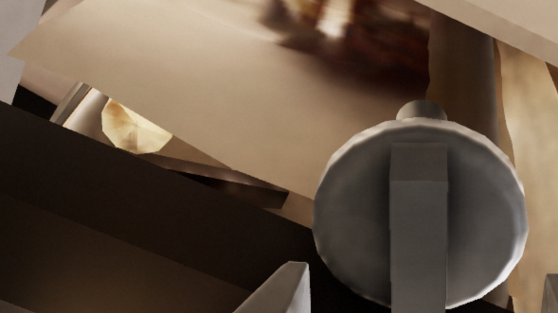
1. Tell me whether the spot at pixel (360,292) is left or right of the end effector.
From what I can see, left.
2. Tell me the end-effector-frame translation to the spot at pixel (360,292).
In the end effector's frame, the offset from the fingertips to the spot at pixel (360,292) is 1.1 cm left, 1.5 cm down and 1.8 cm forward.
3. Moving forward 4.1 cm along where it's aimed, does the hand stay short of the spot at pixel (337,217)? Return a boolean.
False
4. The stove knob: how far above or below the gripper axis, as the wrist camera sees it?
Around 0.7 cm up, I think.
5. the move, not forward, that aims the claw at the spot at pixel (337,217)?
The offset is 1.4 cm left and 0.0 cm up.
